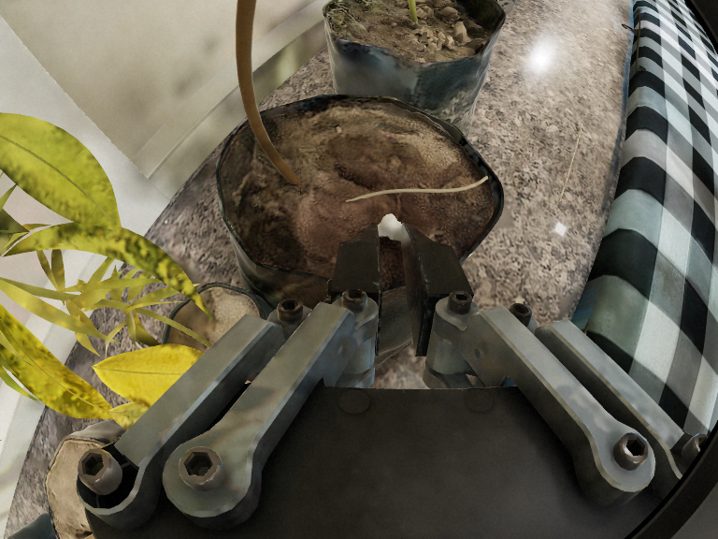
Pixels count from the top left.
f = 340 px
- point (x=325, y=195) or the white pebble at (x=393, y=226) nearer to camera
Answer in a sentence.
- The white pebble at (x=393, y=226) is closer to the camera.
- what depth is point (x=423, y=303) at
(in centimeters) Tell me briefly.
- Roughly 7.8cm from the viewpoint.
- How long would a straight line from the white pebble at (x=393, y=226) to point (x=423, y=303) be? (in centimeters) Tell me briefly.
- Approximately 5.6cm.
- How far from the camera would you say point (x=288, y=217) is? (in centimeters) Tell me briefly.
- Depth: 15.5cm.
- Estimate how far from the lens point (x=381, y=333) is. (in centimeters) Answer in a sentence.
- It's 17.6cm away.
- How far back from the lens is point (x=715, y=352)? (in centimeters) Answer in a sentence.
- I'd say 18.6cm.
